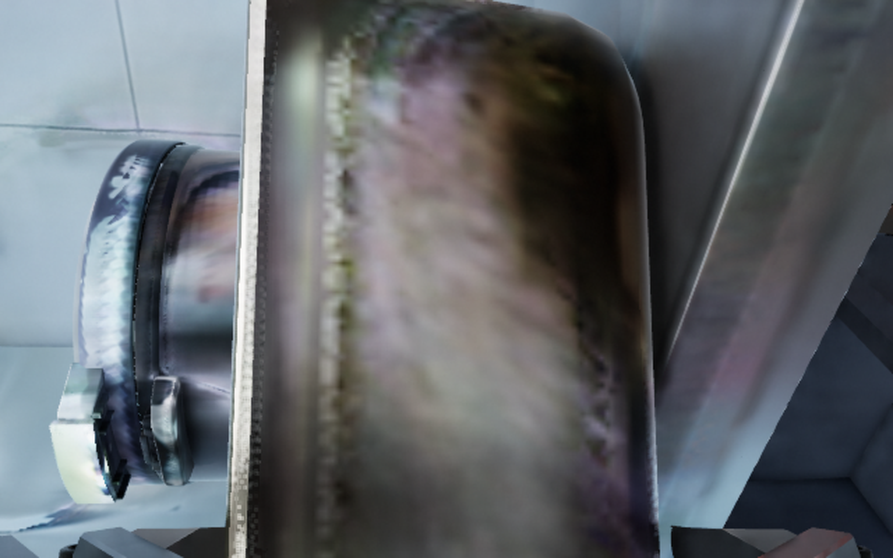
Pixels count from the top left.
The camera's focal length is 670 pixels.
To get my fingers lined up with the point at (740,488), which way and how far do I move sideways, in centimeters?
8.1 centimeters right

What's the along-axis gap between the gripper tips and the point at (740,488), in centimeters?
approximately 1.6 centimeters

